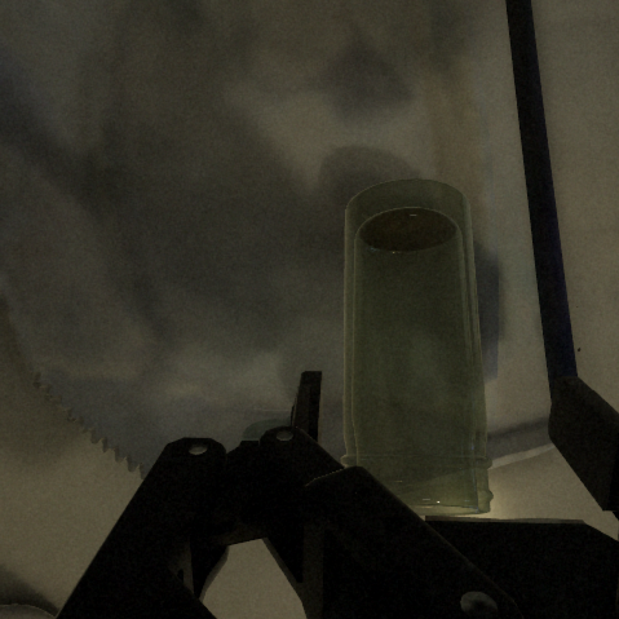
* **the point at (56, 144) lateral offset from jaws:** 13.2 centimeters left
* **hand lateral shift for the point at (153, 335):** 10.3 centimeters left
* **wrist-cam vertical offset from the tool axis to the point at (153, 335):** 0.7 centimeters up
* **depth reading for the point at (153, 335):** 19.9 centimeters
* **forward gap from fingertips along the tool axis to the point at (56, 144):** 3.4 centimeters
